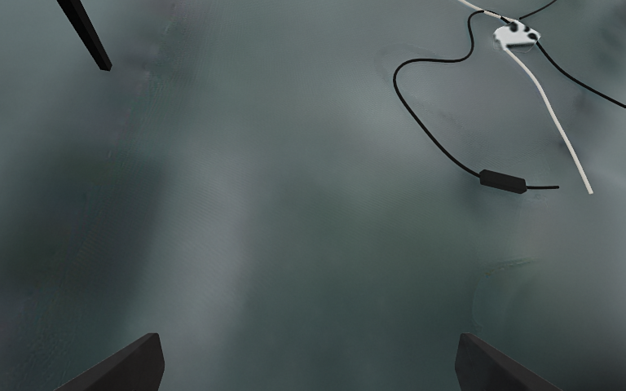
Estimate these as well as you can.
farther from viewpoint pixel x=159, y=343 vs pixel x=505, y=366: pixel x=159, y=343
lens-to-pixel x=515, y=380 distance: 7.1 centimeters
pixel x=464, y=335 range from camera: 9.4 centimeters
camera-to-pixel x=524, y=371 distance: 7.4 centimeters
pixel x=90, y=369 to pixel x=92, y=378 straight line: 0.5 centimeters
